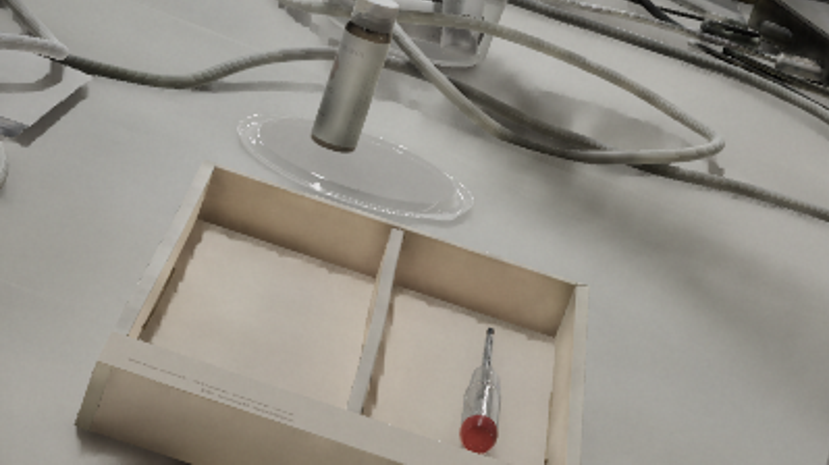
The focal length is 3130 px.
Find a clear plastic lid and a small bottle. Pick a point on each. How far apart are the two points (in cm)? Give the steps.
Clear plastic lid: at (402, 183), depth ~ 153.1 cm
Small bottle: at (356, 73), depth ~ 153.0 cm
Difference in the image plane ~ 5.8 cm
Depth difference = 153.1 - 153.0 = 0.1 cm
Straight-line distance = sqrt(difference in the image plane**2 + depth difference**2) = sqrt(5.8**2 + 0.1**2) = 5.8 cm
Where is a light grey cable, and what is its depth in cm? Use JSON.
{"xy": [497, 106], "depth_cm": 172.1}
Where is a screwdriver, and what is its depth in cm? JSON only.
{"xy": [483, 434], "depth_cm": 121.8}
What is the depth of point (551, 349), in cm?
138.1
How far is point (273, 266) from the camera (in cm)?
136.2
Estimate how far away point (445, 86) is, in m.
1.69
